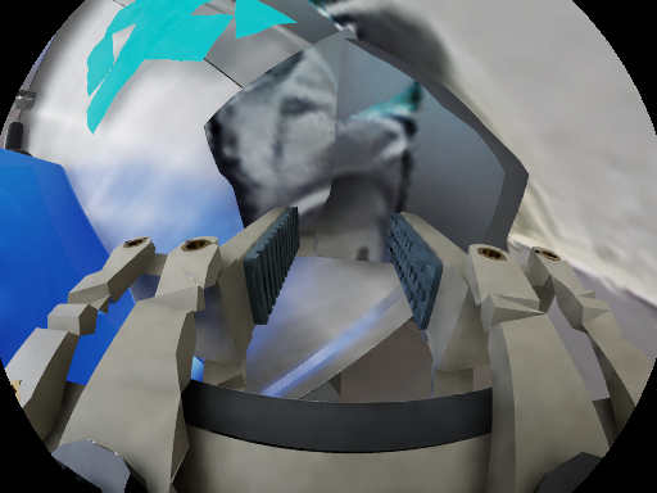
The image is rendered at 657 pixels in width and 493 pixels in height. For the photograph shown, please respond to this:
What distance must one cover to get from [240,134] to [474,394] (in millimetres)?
90

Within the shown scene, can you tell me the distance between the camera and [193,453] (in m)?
0.012

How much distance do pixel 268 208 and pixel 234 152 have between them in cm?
2.6

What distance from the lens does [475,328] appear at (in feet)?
0.126

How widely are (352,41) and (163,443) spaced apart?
11.1cm

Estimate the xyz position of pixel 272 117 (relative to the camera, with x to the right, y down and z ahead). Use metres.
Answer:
(-0.020, -0.046, 0.074)

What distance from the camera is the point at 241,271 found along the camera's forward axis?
4.9 cm

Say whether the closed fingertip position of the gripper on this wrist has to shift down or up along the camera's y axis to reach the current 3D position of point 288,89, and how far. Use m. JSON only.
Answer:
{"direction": "up", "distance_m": 0.048}

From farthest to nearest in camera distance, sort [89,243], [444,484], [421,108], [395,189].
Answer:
1. [89,243]
2. [395,189]
3. [421,108]
4. [444,484]

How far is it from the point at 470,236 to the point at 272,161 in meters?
0.073

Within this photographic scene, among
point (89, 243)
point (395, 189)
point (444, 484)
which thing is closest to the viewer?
point (444, 484)

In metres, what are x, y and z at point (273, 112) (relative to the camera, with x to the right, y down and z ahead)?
(-0.019, -0.047, 0.074)

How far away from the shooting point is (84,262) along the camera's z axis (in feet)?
0.322

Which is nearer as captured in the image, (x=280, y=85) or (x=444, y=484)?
(x=444, y=484)

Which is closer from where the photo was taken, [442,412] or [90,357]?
[442,412]

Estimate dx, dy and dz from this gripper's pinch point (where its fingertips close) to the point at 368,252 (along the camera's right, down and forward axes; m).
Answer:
(0.012, 0.011, 0.005)

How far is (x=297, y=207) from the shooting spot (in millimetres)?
97

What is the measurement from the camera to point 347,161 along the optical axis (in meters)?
0.090

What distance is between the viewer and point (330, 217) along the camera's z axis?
11.1cm

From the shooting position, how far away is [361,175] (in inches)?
3.53

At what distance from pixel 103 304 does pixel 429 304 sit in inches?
2.52

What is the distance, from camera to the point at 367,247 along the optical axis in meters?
0.107

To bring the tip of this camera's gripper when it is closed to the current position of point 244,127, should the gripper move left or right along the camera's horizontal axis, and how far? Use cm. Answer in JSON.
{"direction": "left", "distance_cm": 3.5}

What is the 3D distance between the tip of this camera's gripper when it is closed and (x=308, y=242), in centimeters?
2.3

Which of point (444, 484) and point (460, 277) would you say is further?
point (460, 277)

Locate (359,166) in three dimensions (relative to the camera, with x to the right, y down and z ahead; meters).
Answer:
(0.012, -0.031, 0.088)
